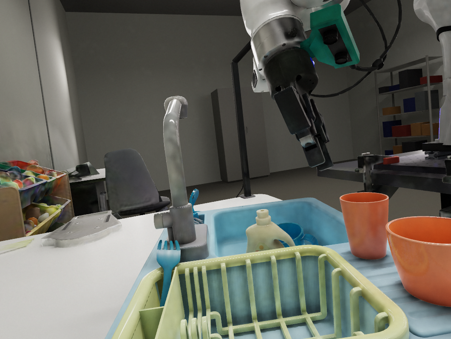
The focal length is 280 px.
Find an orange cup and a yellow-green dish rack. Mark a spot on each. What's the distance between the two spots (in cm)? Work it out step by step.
Orange cup: pixel (366, 224), depth: about 24.7 cm
Yellow-green dish rack: pixel (157, 324), depth: about 21.3 cm
Offset in the image plane: about 18.7 cm
Depth offset = 24.7 - 21.3 = 3.4 cm
Distance = sqrt(offset in the image plane^2 + depth offset^2) = sqrt(18.7^2 + 3.4^2) = 19.0 cm
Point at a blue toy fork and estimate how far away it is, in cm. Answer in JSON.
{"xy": [167, 265], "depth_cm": 27.3}
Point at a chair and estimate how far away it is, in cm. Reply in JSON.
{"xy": [137, 183], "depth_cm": 212.8}
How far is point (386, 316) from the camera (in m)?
0.173
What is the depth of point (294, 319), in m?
0.267
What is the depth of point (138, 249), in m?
0.630
